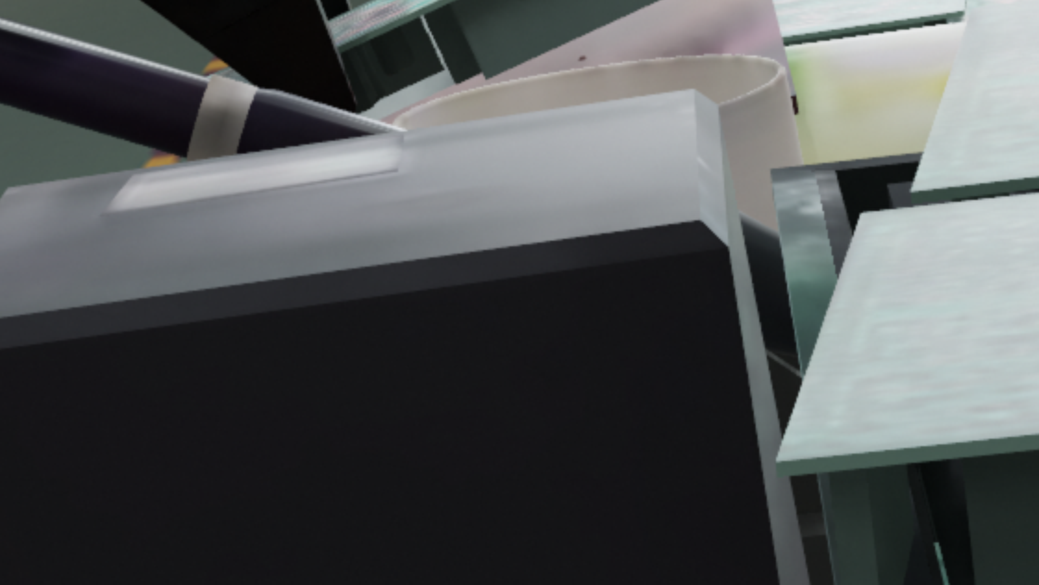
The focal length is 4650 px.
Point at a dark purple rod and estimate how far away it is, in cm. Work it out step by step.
Pixel: (230, 126)
Edge pixels: (79, 127), (101, 46)
Size in pixels = sqrt((101 - 79)^2 + (127 - 46)^2) = 84 px
Actual size: about 1.5 cm
Depth = focal length * actual size / size in pixels = 4650 * 1.5 / 84 = 83.0 cm
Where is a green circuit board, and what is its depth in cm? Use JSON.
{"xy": [554, 8], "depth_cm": 104.7}
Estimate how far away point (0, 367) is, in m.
0.693
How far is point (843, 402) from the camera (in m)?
0.457
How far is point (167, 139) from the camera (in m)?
0.832
